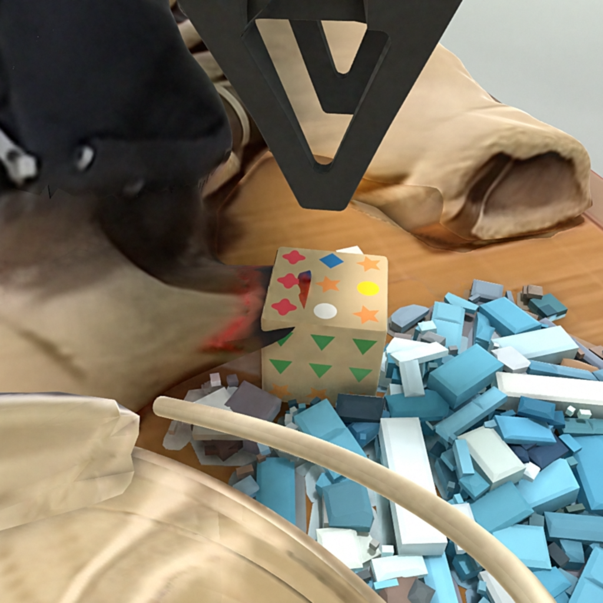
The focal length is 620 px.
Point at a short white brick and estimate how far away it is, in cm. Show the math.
Position in the image: (500, 456)
Edge pixels: (474, 429), (508, 481)
Apparent span = √((508 - 474)² + (481 - 429)²) = 62 px
Real span ≈ 2.5 cm
Distance = focal length · real span / apparent span = 620 · 2.5 / 62 = 25.0 cm
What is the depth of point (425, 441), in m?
0.293
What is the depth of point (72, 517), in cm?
18.3
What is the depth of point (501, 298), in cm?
35.2
